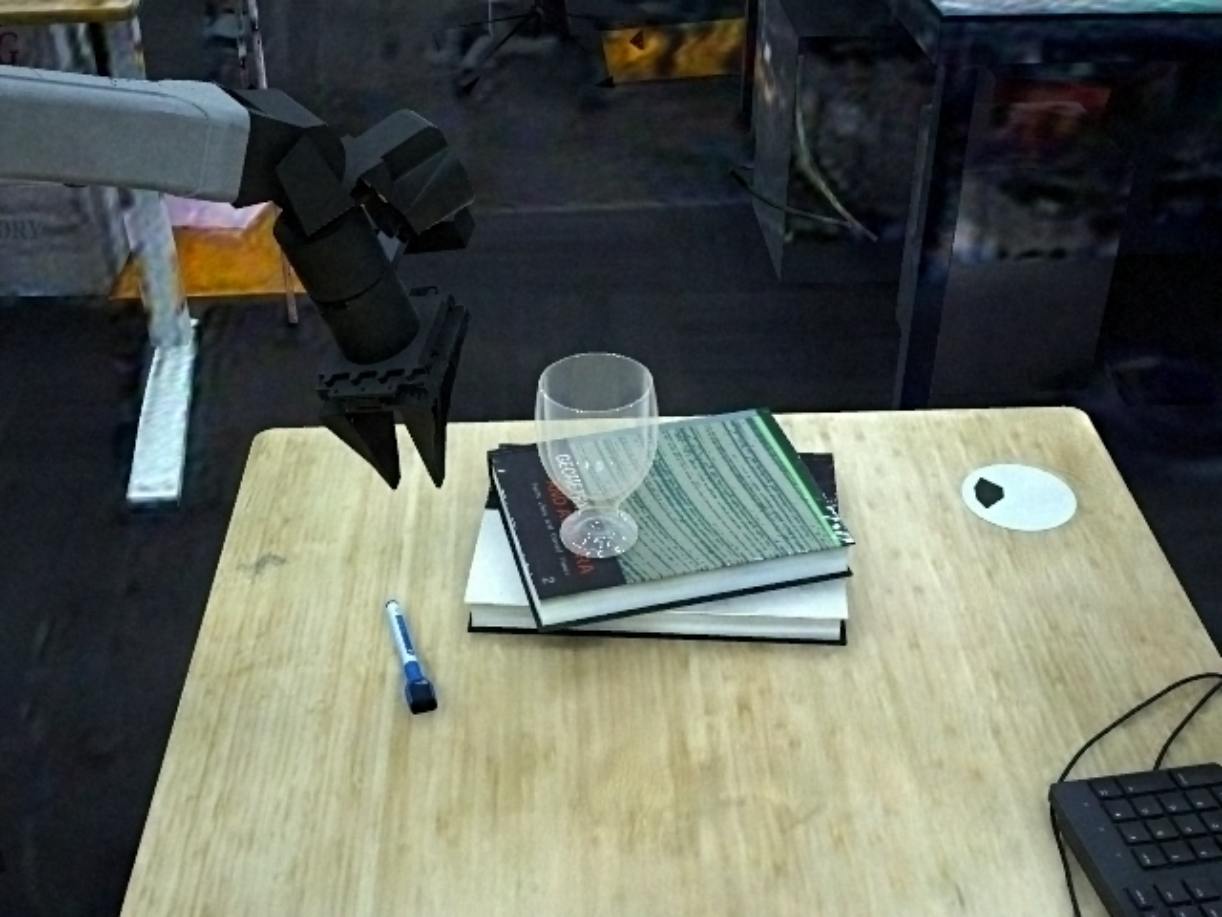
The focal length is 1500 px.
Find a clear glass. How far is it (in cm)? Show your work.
Location: (602, 449)
Edges: (596, 353), (596, 557)
Apparent size = 557 - 353 = 204 px
Real size ~ 14.8 cm
Depth = focal length * real size / apparent size = 1500 * 14.8 / 204 = 108.8 cm
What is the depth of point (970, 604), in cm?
114.6
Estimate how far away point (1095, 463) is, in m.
1.299
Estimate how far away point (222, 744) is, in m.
1.033
